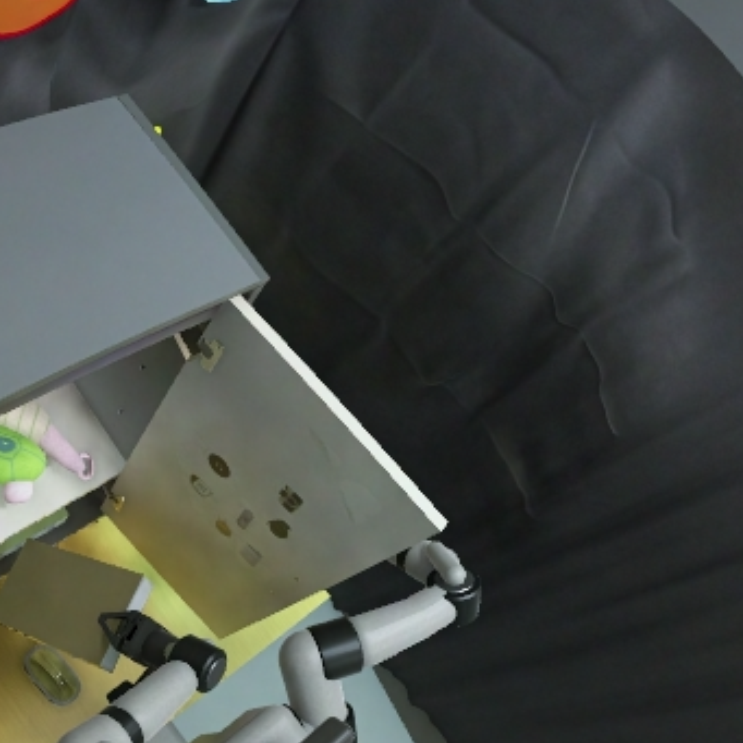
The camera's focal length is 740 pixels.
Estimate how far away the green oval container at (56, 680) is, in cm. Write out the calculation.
Physical span ≈ 13.9 cm
Endpoints: (30, 649), (73, 701)
Apparent span = √((73 − 30)² + (701 − 649)²) = 67 px
Depth = focal length × physical span / apparent span = 740 × 13.9 / 67 = 153.5 cm
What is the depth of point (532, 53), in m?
1.175
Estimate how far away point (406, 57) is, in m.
1.309
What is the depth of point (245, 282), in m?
0.808
